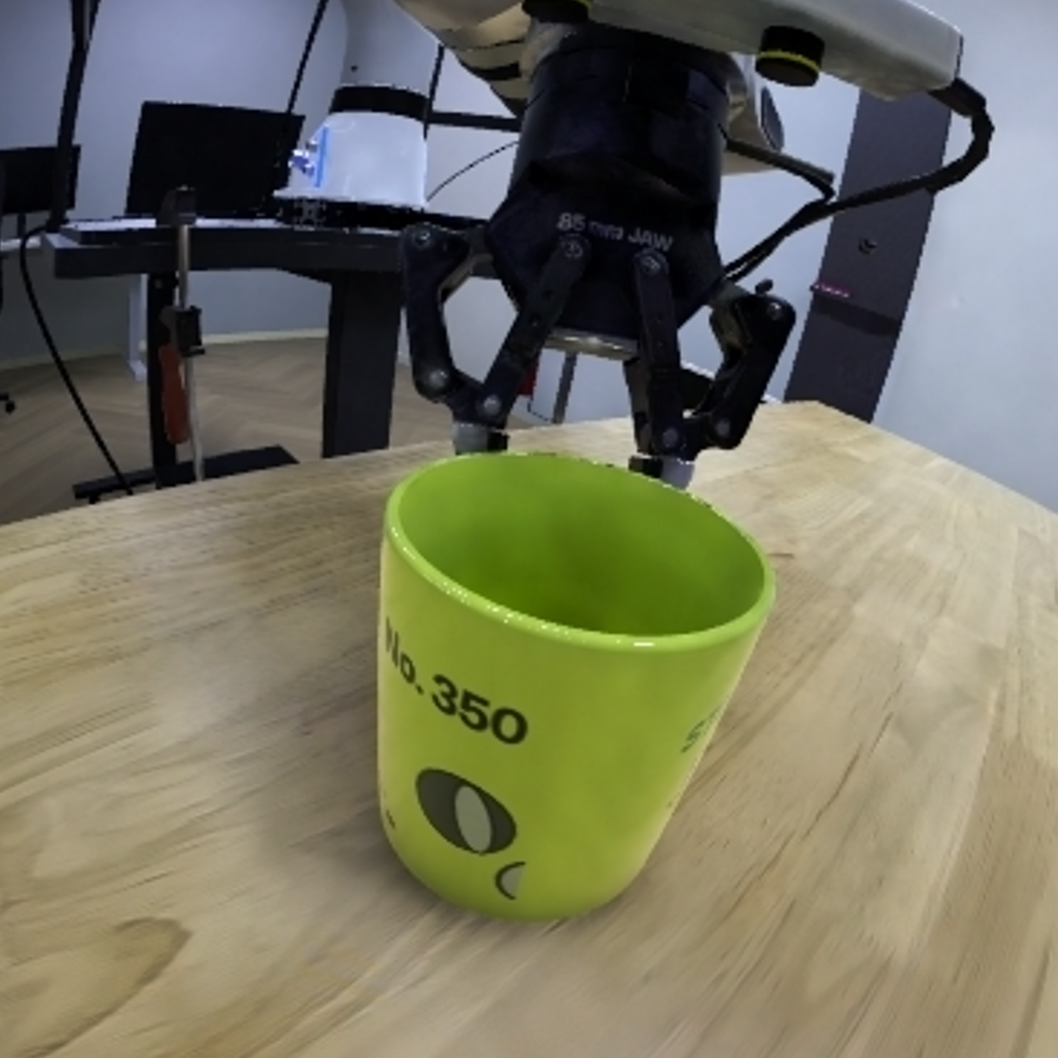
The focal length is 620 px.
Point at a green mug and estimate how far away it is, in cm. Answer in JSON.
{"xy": [529, 566], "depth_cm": 18.0}
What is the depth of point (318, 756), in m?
0.173
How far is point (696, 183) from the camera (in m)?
0.171
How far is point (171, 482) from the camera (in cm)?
85.7
